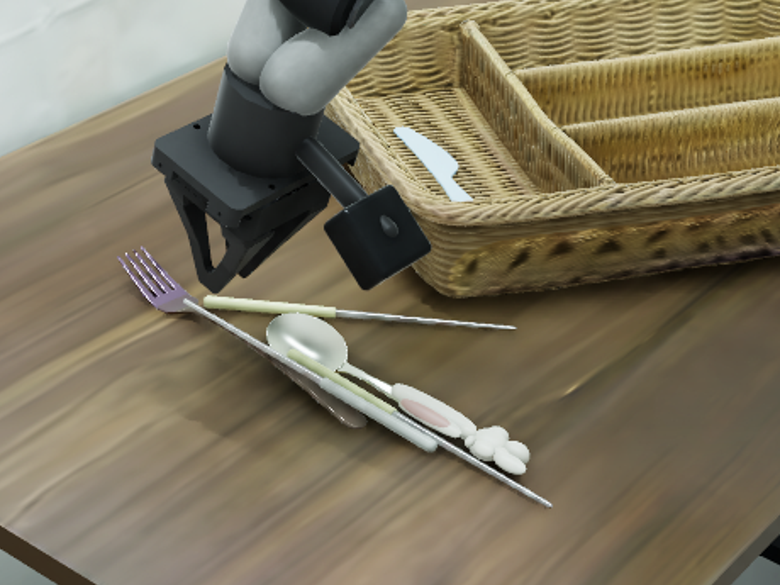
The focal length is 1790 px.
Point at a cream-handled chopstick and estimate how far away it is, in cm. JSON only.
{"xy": [217, 300], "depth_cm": 107.1}
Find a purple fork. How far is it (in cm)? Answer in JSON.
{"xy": [331, 404], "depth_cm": 98.6}
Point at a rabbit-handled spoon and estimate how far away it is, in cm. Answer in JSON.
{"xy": [494, 441], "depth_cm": 94.9}
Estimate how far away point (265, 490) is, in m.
0.927
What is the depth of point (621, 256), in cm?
110.4
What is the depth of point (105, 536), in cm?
89.2
